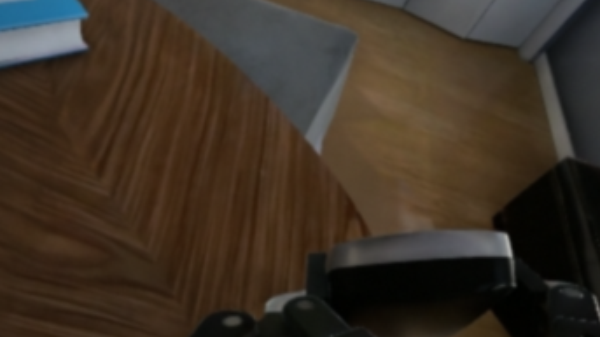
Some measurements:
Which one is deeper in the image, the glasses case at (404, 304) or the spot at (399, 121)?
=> My answer is the spot at (399, 121).
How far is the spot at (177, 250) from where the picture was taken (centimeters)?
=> Around 31.1 cm.
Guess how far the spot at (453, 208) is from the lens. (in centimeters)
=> The camera is 176.8 cm from the spot at (453, 208).
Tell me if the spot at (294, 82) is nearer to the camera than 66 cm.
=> No.
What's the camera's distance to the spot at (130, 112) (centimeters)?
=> The depth is 37.1 cm.
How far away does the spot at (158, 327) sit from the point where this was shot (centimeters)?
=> Around 27.5 cm.
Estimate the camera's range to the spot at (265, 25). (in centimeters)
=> That's 120.0 cm.
